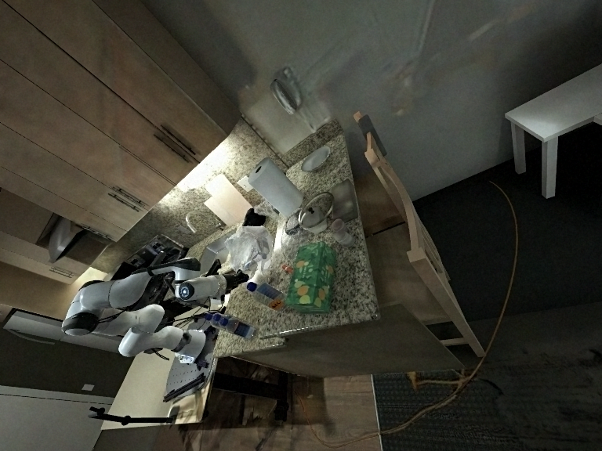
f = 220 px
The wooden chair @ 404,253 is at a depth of 99 centimetres.
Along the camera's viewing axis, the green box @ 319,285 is 69 centimetres out.
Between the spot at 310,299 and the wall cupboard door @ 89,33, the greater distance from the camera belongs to the wall cupboard door @ 89,33.
